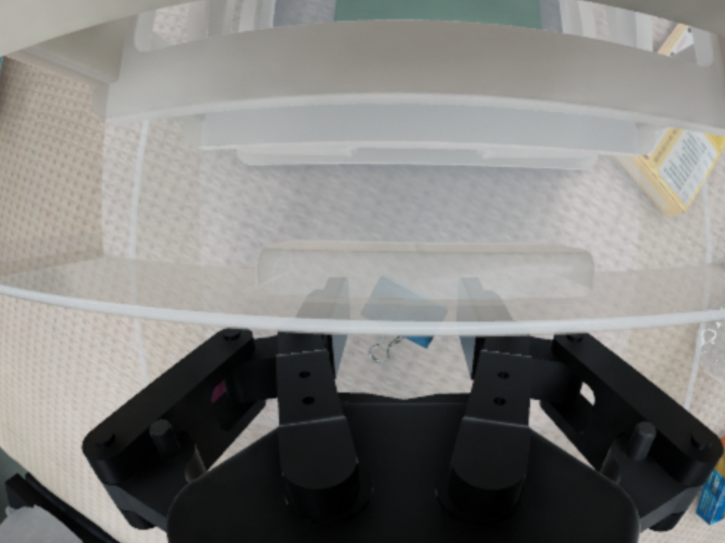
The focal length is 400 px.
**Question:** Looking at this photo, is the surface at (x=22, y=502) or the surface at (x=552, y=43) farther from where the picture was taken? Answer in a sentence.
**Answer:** Of the surface at (x=22, y=502) and the surface at (x=552, y=43), the more remote from the camera is the surface at (x=22, y=502).

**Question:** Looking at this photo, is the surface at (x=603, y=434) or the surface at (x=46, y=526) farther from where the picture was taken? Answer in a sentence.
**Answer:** Of the surface at (x=603, y=434) and the surface at (x=46, y=526), the more remote from the camera is the surface at (x=46, y=526).

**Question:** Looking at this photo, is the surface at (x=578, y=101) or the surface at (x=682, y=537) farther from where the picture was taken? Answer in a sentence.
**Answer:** Of the surface at (x=578, y=101) and the surface at (x=682, y=537), the more remote from the camera is the surface at (x=682, y=537).

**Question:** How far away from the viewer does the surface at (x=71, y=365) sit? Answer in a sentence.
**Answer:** The camera sees the surface at (x=71, y=365) at a depth of 26.8 cm.

